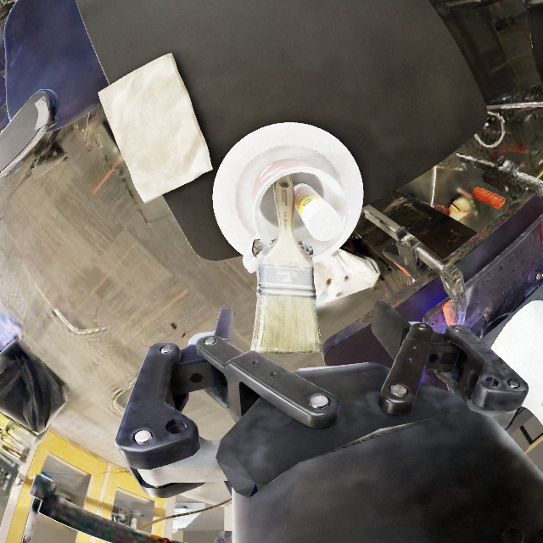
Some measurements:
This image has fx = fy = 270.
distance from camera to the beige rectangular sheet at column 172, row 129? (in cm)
Approx. 28.3 cm.
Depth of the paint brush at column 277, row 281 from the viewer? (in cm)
Approx. 25.1 cm.
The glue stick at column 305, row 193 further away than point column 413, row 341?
Yes.
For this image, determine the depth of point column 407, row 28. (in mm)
Approx. 230 mm.
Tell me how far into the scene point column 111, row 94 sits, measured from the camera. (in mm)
Approx. 251 mm.
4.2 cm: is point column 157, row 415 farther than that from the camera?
Yes.
